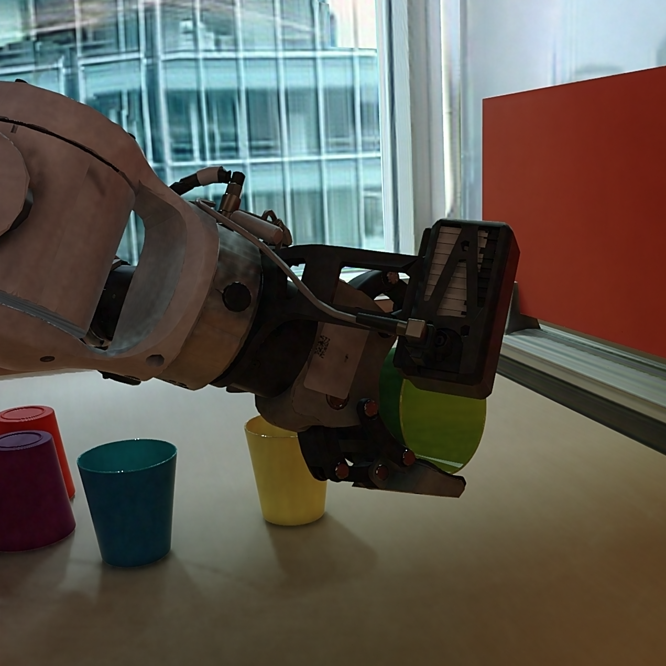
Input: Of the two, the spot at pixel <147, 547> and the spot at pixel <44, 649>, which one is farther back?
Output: The spot at pixel <147, 547>
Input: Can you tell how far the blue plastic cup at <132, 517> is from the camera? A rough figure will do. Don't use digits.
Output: Twenty-five inches
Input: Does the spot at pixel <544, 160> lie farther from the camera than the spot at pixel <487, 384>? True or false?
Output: True
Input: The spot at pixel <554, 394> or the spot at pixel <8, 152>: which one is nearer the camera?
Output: The spot at pixel <8, 152>
